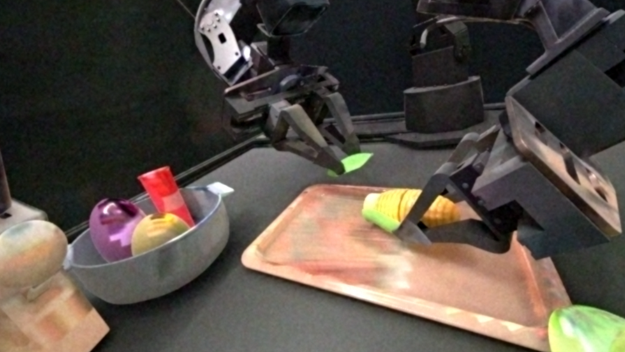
Prompt: how far behind the cream oval toy at [19, 262], depth-wise, is the yellow corn at [387, 207] (meters)? A rough figure will do. Answer in JSON.
Response: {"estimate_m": 0.09}

Prompt: what is distance of the grey bowl at [115, 280] to the camera
In meters, please. A rough figure will do. Answer in JSON.
Response: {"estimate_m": 0.17}

Prompt: Estimate the real-world distance between the cream oval toy at [19, 262] and the grey bowl at [115, 280]. In meters, please. A rough figure will do. Answer in JSON.
Response: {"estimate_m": 0.07}

Prompt: Please determine whether the spot at pixel [483, 274] is closer to the camera than the spot at pixel [408, 251]. Answer in JSON.
Response: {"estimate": true}

Prompt: Camera-to-spot at pixel [371, 262] range (meters)? A rough figure will do. Answer in JSON.
Response: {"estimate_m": 0.19}

Prompt: Which is closer to the camera if you compare the spot at pixel [275, 271] and the spot at pixel [284, 124]? Answer in JSON.
Response: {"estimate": "spot at pixel [275, 271]"}

Prompt: Say the depth of the spot at pixel [102, 338]. In meters, please. A rough figure will do. Answer in JSON.
Response: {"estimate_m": 0.18}

